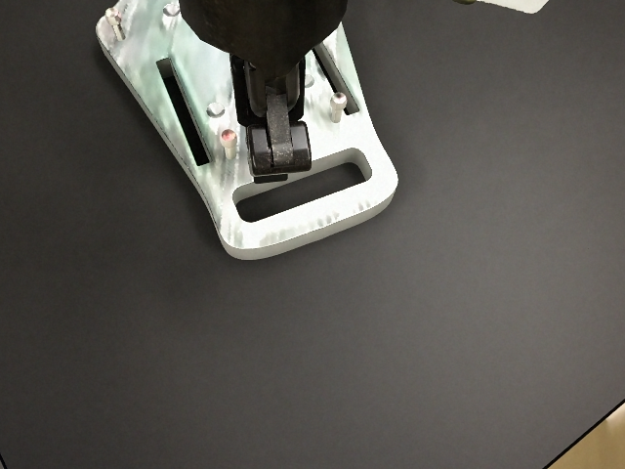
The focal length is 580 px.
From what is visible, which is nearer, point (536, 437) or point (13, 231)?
point (536, 437)

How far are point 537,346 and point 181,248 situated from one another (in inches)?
9.58

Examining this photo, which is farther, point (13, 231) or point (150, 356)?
point (13, 231)

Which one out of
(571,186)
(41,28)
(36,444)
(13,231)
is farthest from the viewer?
(41,28)

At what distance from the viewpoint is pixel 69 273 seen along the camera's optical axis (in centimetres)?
37.8

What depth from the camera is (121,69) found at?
41.8 cm

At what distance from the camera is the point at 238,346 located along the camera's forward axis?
0.365 m

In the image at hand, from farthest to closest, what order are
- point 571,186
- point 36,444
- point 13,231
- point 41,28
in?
point 41,28
point 571,186
point 13,231
point 36,444

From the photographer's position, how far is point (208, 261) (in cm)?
38.6

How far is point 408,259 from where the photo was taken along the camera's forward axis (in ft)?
1.293

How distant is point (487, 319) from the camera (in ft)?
1.248

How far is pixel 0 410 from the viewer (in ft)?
1.123

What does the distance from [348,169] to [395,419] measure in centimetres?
17.5

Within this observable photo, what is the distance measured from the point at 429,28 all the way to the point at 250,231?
0.779 feet

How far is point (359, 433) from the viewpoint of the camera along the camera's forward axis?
0.348 meters

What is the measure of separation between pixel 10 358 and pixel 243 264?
0.512ft

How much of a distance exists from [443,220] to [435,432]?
143mm

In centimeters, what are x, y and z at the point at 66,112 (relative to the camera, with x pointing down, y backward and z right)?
(-9.1, -42.5, -18.3)

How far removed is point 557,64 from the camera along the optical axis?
1.529 ft

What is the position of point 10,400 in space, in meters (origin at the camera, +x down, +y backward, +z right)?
(0.100, -0.345, -0.183)

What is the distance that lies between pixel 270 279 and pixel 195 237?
0.060m

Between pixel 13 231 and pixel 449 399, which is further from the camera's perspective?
pixel 13 231

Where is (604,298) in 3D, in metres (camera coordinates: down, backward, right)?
(0.043, -0.390, 0.196)
